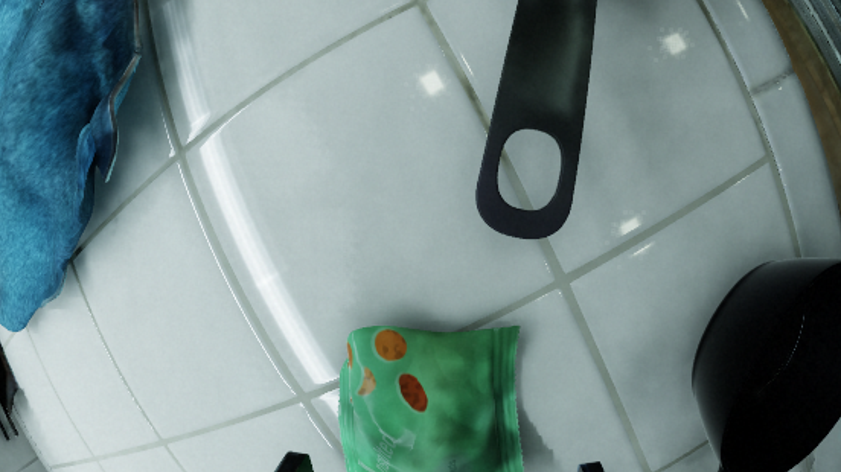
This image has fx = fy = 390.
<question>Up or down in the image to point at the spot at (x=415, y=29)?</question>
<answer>up</answer>
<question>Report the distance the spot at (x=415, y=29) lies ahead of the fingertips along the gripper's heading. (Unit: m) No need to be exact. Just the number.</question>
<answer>0.02</answer>
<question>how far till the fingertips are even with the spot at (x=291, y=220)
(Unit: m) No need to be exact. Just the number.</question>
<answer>0.02</answer>
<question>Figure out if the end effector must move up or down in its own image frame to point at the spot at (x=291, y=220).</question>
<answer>up</answer>
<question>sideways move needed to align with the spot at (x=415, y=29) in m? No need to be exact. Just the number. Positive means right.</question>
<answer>-0.01</answer>
